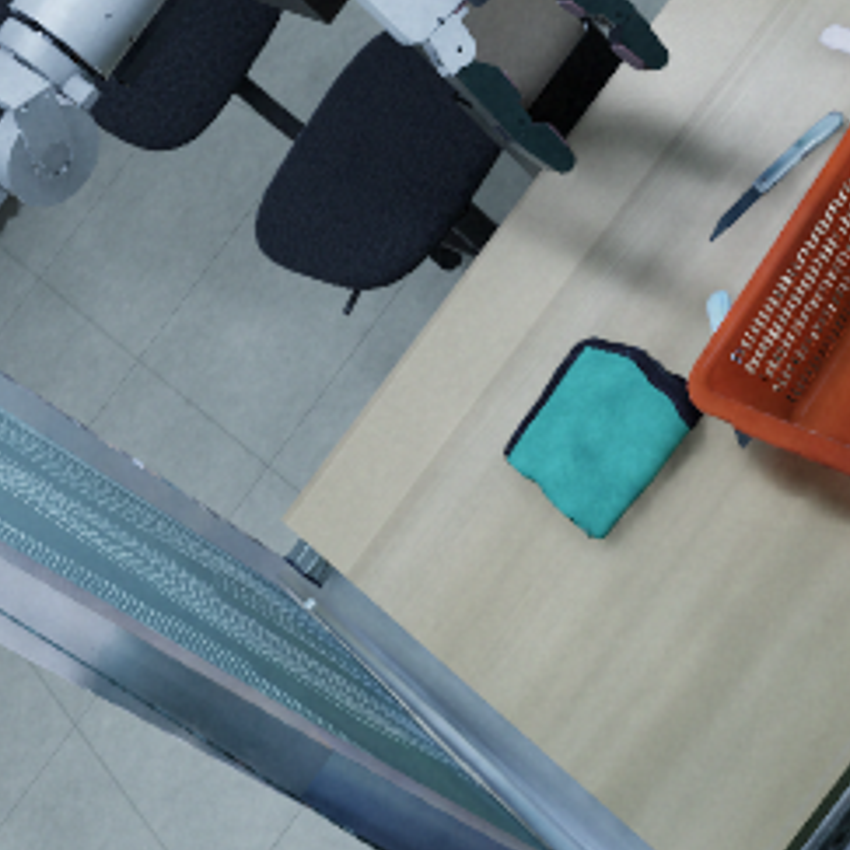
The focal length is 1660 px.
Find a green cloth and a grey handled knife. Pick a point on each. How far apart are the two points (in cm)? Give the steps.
Green cloth: pixel (592, 431), depth ≈ 150.3 cm
Grey handled knife: pixel (823, 131), depth ≈ 152.9 cm
Gap across the image ≈ 35.1 cm
Depth gap = 152.9 - 150.3 = 2.6 cm
Straight-line distance = √(gap across the image² + depth gap²) = √(35.1² + 2.6²) = 35.2 cm
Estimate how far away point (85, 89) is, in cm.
155.2
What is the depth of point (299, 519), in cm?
176.8
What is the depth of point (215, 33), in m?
2.56
